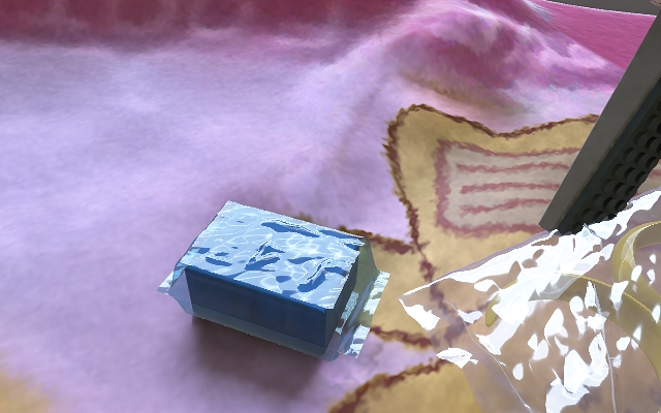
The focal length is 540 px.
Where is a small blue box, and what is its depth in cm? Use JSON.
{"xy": [334, 290], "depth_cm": 13.6}
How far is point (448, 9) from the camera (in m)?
0.270
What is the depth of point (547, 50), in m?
0.288
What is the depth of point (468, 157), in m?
0.219
